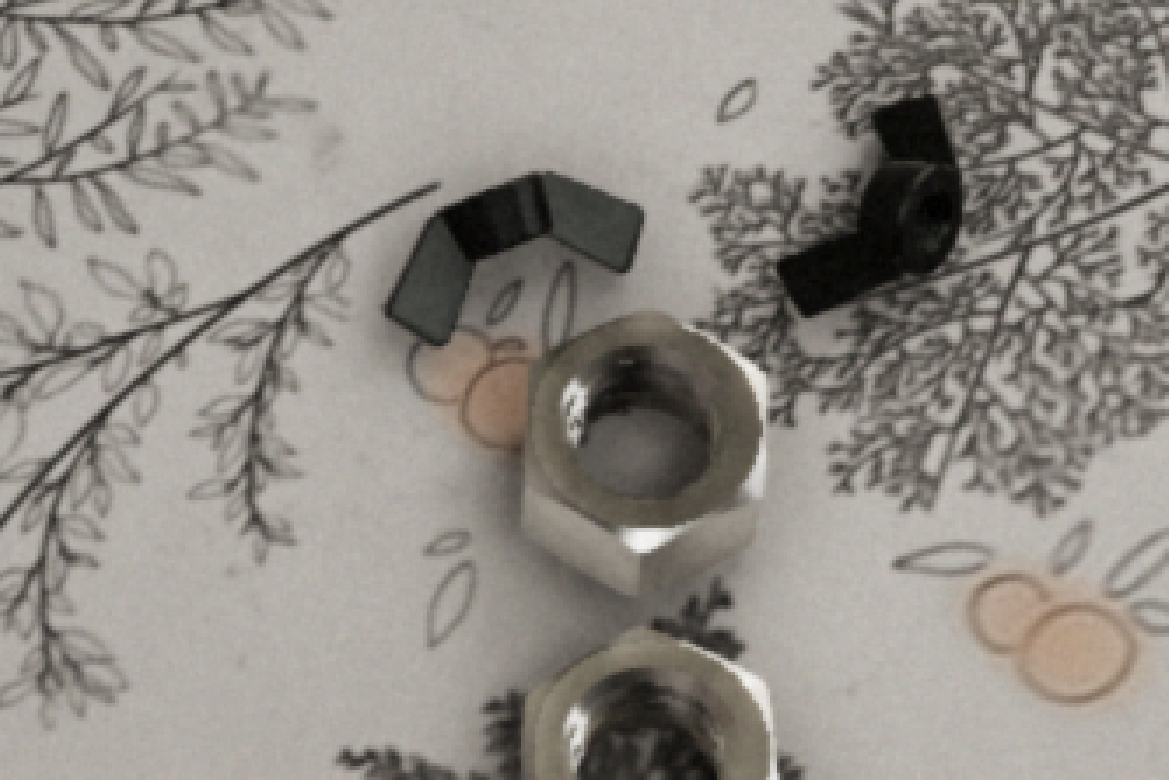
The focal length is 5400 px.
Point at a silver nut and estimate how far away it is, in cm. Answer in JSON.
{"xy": [561, 708], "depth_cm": 49.9}
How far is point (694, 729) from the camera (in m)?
0.509
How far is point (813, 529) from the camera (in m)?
0.523
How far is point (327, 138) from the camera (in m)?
0.541
